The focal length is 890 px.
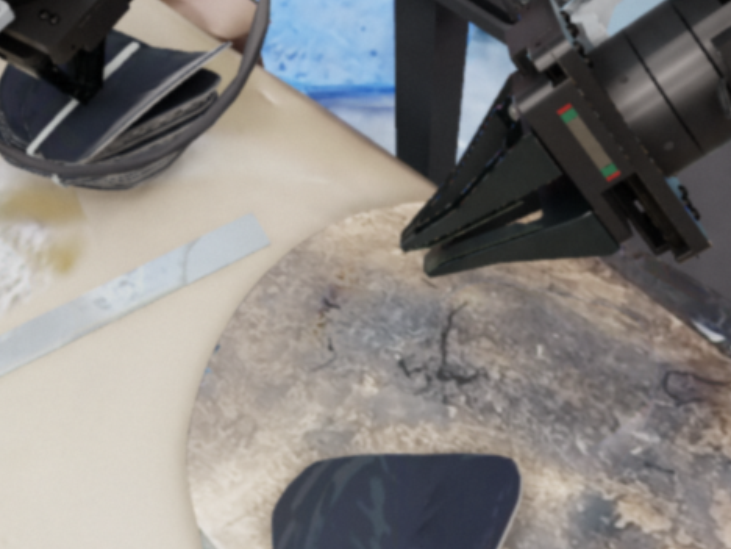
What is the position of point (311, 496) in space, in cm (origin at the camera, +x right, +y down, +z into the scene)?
(-2.6, 10.8, 43.0)

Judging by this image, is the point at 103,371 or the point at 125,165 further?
the point at 103,371

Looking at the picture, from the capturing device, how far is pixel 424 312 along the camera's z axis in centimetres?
47.9

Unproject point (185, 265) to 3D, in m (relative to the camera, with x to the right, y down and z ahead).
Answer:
(-0.105, -0.005, 0.513)

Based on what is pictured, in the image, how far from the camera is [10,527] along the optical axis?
0.448m

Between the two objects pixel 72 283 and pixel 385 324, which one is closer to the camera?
pixel 385 324

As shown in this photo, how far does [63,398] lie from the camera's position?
47.9cm

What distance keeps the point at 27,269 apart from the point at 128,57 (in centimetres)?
13.9

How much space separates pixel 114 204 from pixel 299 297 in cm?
13.8

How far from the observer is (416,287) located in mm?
486

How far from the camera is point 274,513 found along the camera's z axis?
42.5 cm

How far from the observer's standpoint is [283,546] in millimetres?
418

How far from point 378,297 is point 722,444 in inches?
7.28

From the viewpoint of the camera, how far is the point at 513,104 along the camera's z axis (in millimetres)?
354

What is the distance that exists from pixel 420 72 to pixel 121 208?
302 mm

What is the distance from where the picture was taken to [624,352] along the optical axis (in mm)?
464

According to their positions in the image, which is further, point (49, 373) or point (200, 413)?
point (49, 373)

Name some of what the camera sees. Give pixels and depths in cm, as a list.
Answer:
- steel ruler (117, 299): 50.4 cm
- dark insole (344, 543): 42.0 cm
